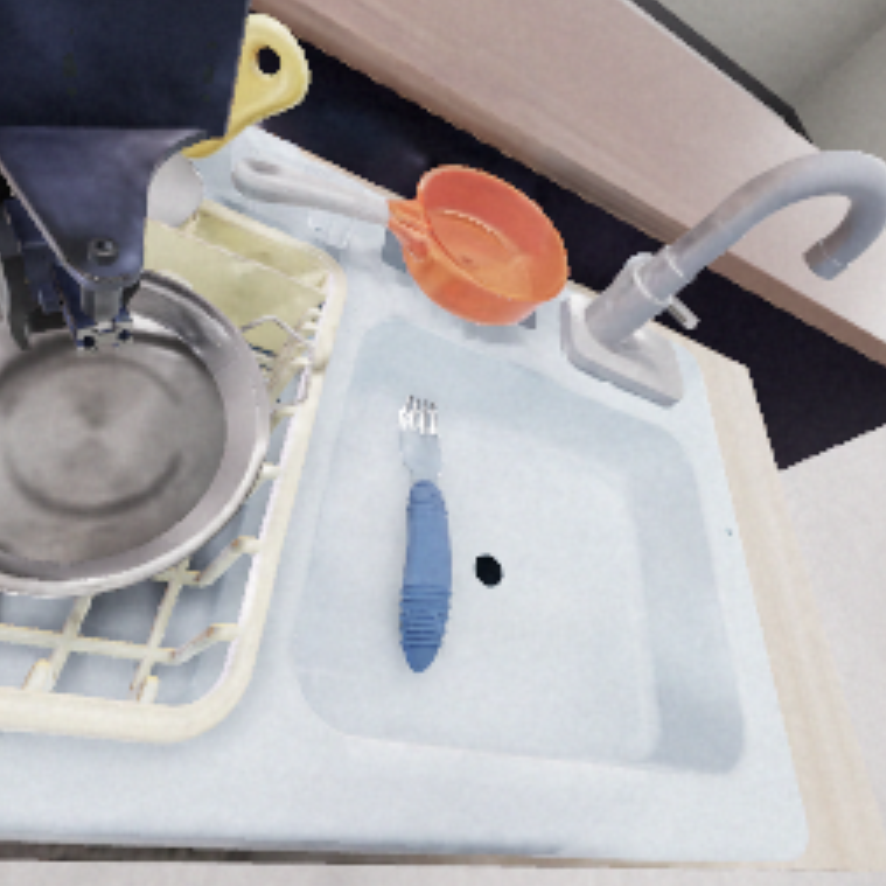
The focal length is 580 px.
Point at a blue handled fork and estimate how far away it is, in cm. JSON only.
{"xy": [421, 551], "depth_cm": 25.6}
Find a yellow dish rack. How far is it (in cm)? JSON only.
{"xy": [208, 260], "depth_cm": 23.2}
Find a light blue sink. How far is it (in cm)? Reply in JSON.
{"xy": [663, 705], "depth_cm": 29.2}
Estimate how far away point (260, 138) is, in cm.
24.8
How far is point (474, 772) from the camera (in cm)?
18.5
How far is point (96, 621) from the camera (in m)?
0.20
